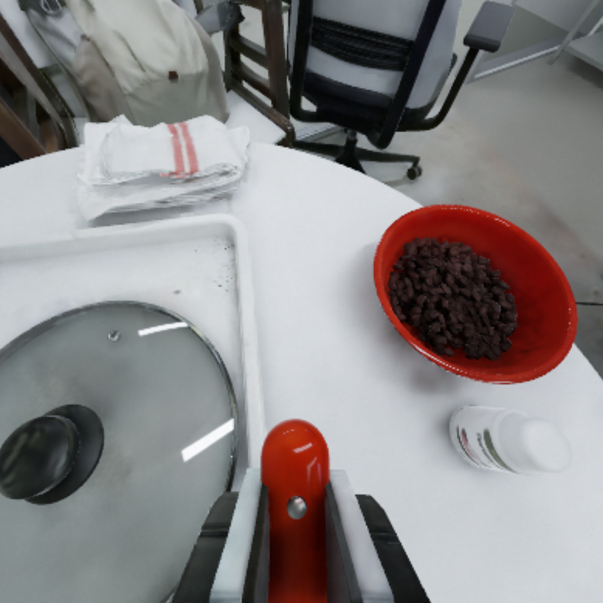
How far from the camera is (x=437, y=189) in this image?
52.55 inches

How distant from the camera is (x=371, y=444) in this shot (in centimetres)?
24.2

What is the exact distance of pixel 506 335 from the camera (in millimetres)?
258

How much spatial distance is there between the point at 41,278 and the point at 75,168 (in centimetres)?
16.8

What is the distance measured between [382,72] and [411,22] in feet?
0.39

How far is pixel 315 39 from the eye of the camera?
71.1 centimetres

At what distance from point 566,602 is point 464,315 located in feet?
0.66

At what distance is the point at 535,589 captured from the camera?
217mm

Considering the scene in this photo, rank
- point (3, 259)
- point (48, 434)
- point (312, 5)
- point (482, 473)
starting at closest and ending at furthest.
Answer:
point (48, 434) < point (482, 473) < point (3, 259) < point (312, 5)

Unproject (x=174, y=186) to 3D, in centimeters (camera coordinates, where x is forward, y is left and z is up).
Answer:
(28.7, 14.4, 13.2)

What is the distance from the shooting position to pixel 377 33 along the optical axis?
0.65 metres

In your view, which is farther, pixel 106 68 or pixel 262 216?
pixel 106 68

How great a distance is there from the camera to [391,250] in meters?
0.27

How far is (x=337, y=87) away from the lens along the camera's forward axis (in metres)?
0.81

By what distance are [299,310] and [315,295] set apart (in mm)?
24

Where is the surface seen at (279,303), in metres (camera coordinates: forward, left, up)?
(0.281, 0.024, 0.002)

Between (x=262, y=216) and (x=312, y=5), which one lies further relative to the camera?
(x=312, y=5)
